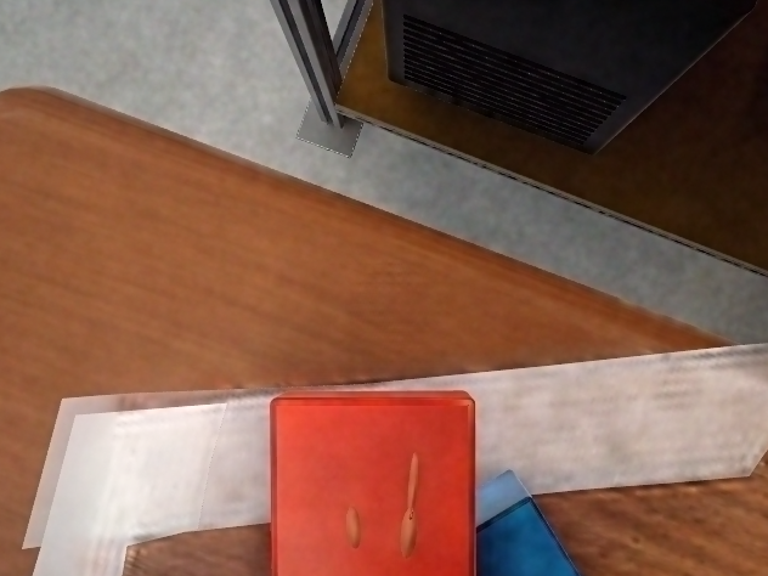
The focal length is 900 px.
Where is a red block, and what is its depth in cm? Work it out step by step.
Pixel: (393, 510)
Opposite edges: (270, 545), (476, 545)
Span in the image = 476 - 270 = 206 px
Actual span ≈ 2.8 cm
Depth = focal length * actual span / span in the image = 900 * 2.8 / 206 = 12.2 cm
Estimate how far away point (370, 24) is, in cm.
65.4
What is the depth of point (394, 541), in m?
0.124
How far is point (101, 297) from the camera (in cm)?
16.6
